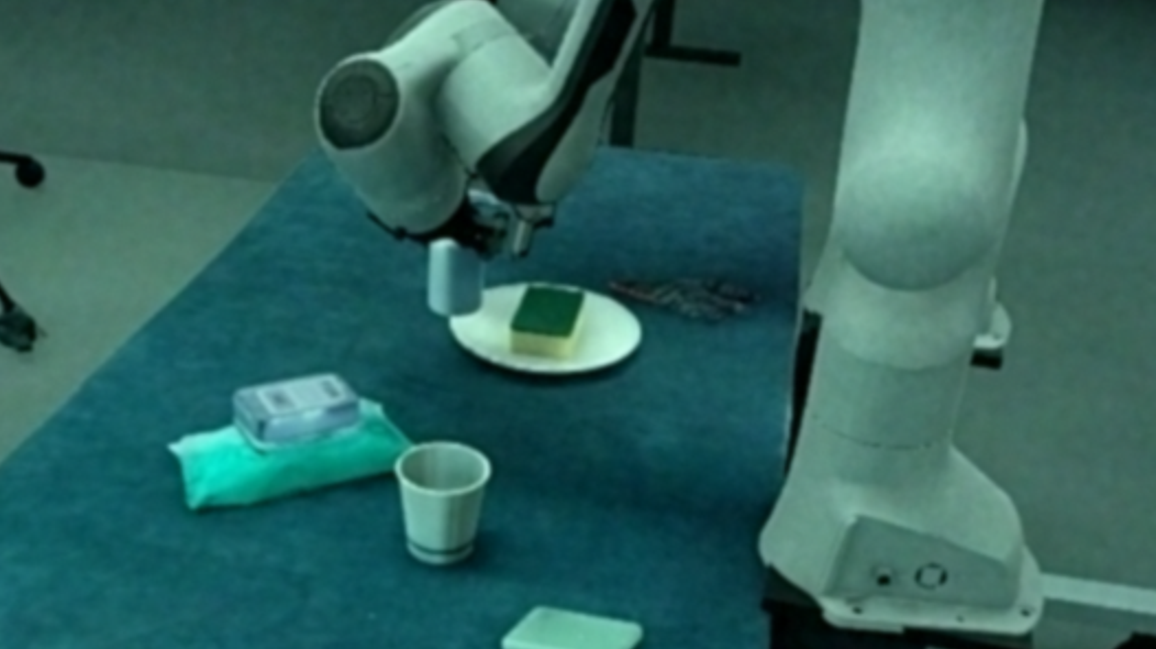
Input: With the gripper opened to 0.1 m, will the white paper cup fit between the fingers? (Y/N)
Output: Y
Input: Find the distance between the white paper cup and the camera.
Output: Roughly 1.051 m.
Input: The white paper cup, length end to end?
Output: Estimated 0.097 m.
